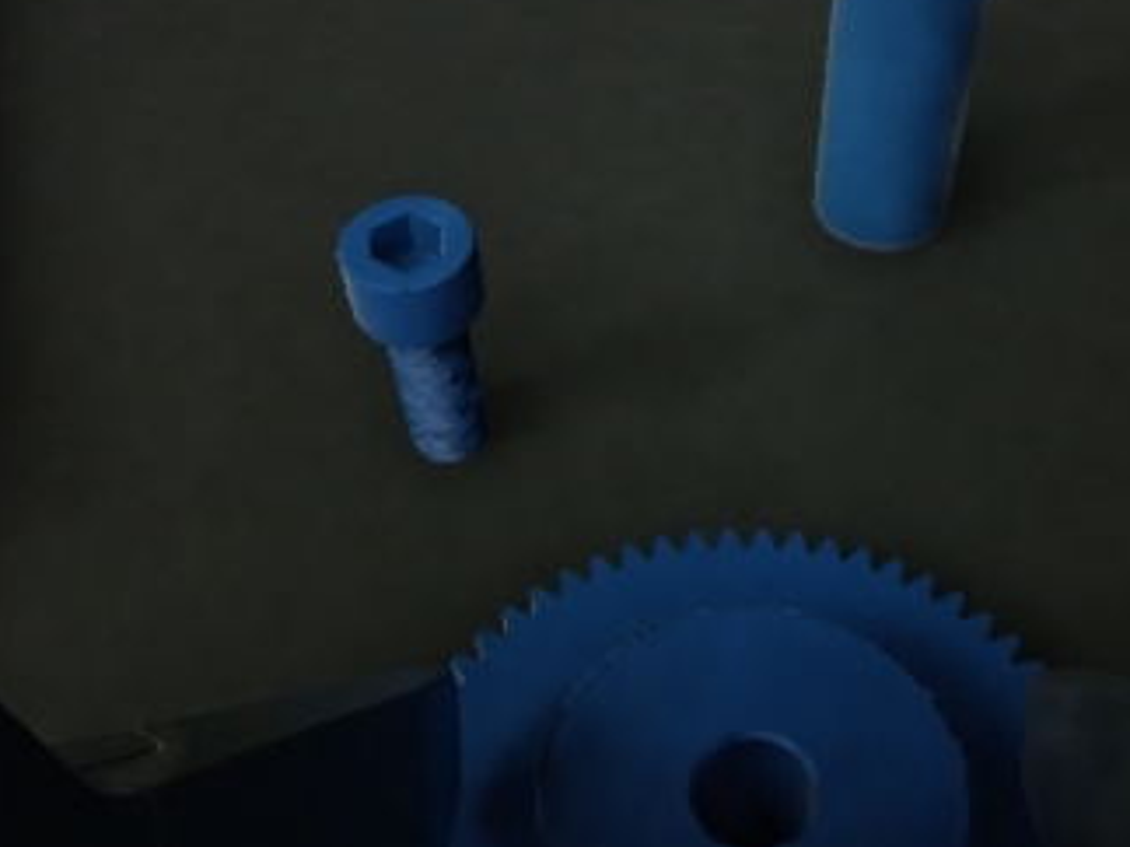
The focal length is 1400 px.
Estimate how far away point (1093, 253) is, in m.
0.17
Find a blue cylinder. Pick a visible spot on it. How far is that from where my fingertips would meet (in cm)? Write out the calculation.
Where the fingertips would meet: pixel (741, 741), depth ≈ 11.3 cm
Blue cylinder: pixel (876, 162), depth ≈ 15.7 cm
Ahead = object depth - fingertip depth = 15.7 - 11.3 = 4.4 cm
Right of the fingertips ≈ 1.7 cm
Down from the fingertips ≈ -5.7 cm
Straight-line distance = sqrt(ahead^2 + right^2 + down^2) = sqrt(4.4^2 + 1.7^2 + (-5.7)^2) = 7.4 cm
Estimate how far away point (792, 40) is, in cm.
19.2
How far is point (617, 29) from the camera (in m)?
0.19
